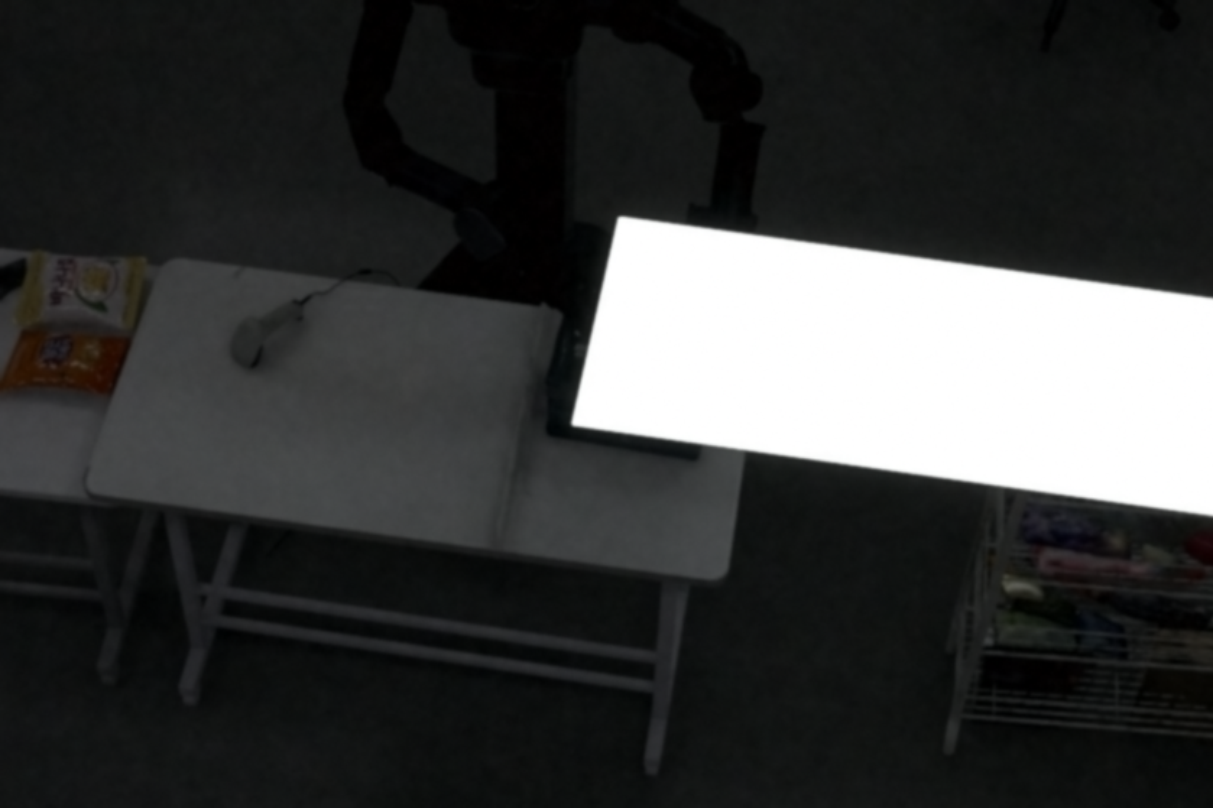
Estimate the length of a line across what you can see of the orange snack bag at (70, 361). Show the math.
Real span ≈ 21.6 cm
Endpoints: (8, 360), (118, 363)
Span in pixels = √((118 - 8)² + (363 - 360)²) = 110 px
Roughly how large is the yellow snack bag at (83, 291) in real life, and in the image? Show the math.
Real span ≈ 22.9 cm
Endpoints: (23, 287), (138, 295)
Span in pixels = √((138 - 23)² + (295 - 287)²) = 115 px
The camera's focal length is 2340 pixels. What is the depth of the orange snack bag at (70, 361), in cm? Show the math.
Distance from the camera = focal length × real span / span in pixels = 2340 × 21.6 / 110 = 459.5 cm
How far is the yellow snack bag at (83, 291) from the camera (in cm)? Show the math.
Distance from the camera = focal length × real span / span in pixels = 2340 × 22.9 / 115 = 466.0 cm
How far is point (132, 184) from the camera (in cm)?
583.9
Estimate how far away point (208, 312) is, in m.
4.603
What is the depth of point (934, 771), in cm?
493.9
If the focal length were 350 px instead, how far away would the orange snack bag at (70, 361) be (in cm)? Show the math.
Distance from the camera = focal length × real span / span in pixels = 350 × 21.6 / 110 = 68.7 cm
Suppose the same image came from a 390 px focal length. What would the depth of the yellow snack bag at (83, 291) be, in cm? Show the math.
Distance from the camera = focal length × real span / span in pixels = 390 × 22.9 / 115 = 77.7 cm
